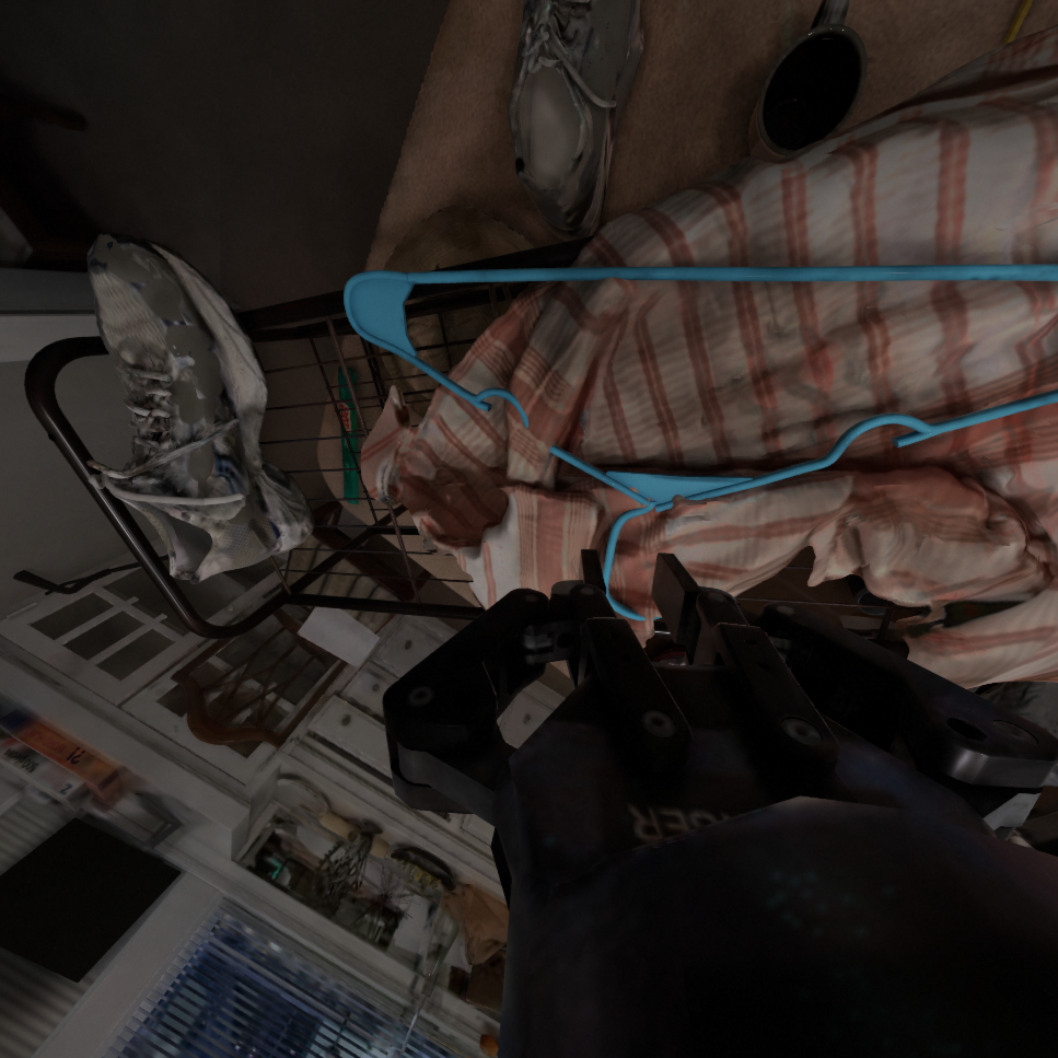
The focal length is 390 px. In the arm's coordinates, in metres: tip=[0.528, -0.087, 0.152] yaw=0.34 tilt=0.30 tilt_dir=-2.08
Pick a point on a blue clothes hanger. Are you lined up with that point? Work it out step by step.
Blue clothes hanger: at (378, 305)
Spot straight below the gripper: (637, 484)
Gap right in the picture ≈ -0.178 m
Gap up in the picture ≈ 0.097 m
Picture right, in the arm's axes = (cos(yaw), sin(yaw)) = (cos(0.34), sin(0.34)) = (0.943, 0.333)
Picture up, in the arm's axes = (-sin(yaw), cos(yaw)) = (-0.333, 0.943)
Move = gap right × picture right + gap up × picture up = -0.178 × (0.943, 0.333) + 0.097 × (-0.333, 0.943) = (-0.200, 0.032) m
New position = tip + move = (0.528, -0.087) + (-0.200, 0.032) = (0.328, -0.055) m
Distance to move = √((-0.200)² + 0.032²) = 0.203 m
Lined up (within 0.02 m)? 0.203 ≥ 0.02, so no
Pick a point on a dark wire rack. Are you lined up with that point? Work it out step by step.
Dark wire rack: at (46, 358)
Spot straight below the gripper: (637, 484)
Gap right in the picture ≈ -0.435 m
Gap up in the picture ≈ 0.055 m
Picture right, in the arm's axes = (cos(yaw), sin(yaw)) = (cos(0.34), sin(0.34)) = (0.943, 0.333)
Picture up, in the arm's axes = (-sin(yaw), cos(yaw)) = (-0.333, 0.943)
Move = gap right × picture right + gap up × picture up = -0.435 × (0.943, 0.333) + 0.055 × (-0.333, 0.943) = (-0.429, -0.093) m
New position = tip + move = (0.528, -0.087) + (-0.429, -0.093) = (0.099, -0.180) m
Distance to move = √((-0.429)² + (-0.093)²) = 0.439 m
Lined up (within 0.02 m)? 0.439 ≥ 0.02, so no
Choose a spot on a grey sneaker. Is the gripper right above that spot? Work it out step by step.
Grey sneaker: at (194, 339)
Spot straight below the gripper: (637, 484)
Gap right in the picture ≈ -0.322 m
Gap up in the picture ≈ 0.071 m
Picture right, in the arm's axes = (cos(yaw), sin(yaw)) = (cos(0.34), sin(0.34)) = (0.943, 0.333)
Picture up, in the arm's axes = (-sin(yaw), cos(yaw)) = (-0.333, 0.943)
Move = gap right × picture right + gap up × picture up = -0.322 × (0.943, 0.333) + 0.071 × (-0.333, 0.943) = (-0.327, -0.040) m
New position = tip + move = (0.528, -0.087) + (-0.327, -0.040) = (0.201, -0.127) m
Distance to move = √((-0.327)² + (-0.040)²) = 0.329 m
Lined up (within 0.02 m)? 0.329 ≥ 0.02, so no
